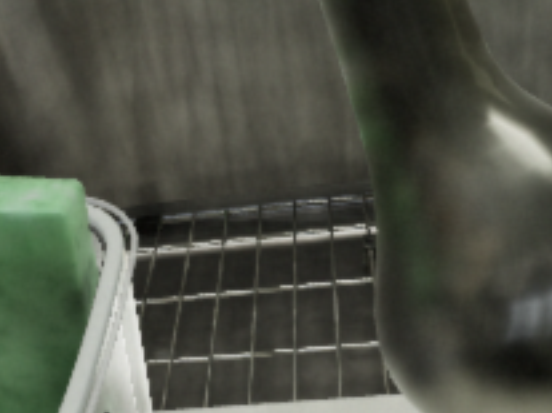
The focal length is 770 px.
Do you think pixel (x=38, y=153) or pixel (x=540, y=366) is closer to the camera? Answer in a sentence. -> Pretty sure it's pixel (x=540, y=366).
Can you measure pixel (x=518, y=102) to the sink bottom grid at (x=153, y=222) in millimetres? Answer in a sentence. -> That's roughly 549 millimeters.
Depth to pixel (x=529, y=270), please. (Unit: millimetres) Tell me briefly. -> Depth: 69 millimeters.
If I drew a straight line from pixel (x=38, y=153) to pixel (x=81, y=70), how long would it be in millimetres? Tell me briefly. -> Best guess: 70 millimeters.
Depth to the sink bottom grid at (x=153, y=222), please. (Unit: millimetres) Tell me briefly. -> Close to 613 millimeters.
